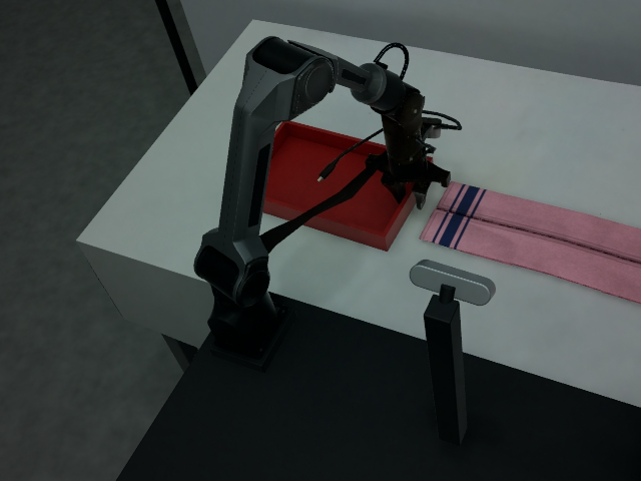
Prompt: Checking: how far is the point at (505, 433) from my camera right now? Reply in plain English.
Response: The point at (505, 433) sits 105.2 centimeters from the camera.

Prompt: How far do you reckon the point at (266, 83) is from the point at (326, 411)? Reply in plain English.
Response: The estimated distance from the point at (326, 411) to the point at (266, 83) is 44.9 centimeters.

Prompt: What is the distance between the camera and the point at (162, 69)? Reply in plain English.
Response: Looking through the camera, the point at (162, 69) is about 304.2 centimeters away.

